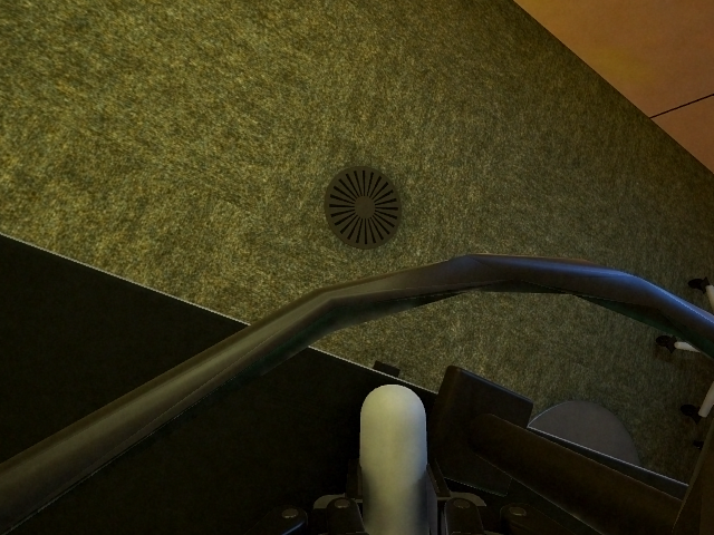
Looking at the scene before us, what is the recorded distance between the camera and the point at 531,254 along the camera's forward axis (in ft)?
4.01

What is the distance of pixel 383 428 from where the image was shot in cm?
16.3

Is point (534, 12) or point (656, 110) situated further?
point (656, 110)

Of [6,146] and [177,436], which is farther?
[6,146]

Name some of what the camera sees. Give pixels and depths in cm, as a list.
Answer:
- chair (686, 409): 145.1 cm

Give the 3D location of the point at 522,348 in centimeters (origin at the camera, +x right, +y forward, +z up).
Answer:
(52.2, 119.4, -25.5)

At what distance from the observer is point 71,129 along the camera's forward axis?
77.1 cm

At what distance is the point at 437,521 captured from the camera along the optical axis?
0.474ft

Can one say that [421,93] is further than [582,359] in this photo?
No

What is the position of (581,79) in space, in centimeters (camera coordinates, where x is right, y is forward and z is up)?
(79.8, 134.5, 66.7)

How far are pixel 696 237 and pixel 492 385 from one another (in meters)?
1.91

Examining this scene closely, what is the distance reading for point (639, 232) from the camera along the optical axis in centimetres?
143.2

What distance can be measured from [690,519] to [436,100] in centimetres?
121.5

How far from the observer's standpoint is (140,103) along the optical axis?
819 millimetres

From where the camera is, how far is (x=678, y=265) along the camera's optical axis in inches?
59.63

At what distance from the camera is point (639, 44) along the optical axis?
121.9 centimetres

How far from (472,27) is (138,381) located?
1359mm

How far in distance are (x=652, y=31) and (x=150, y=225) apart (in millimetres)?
1540
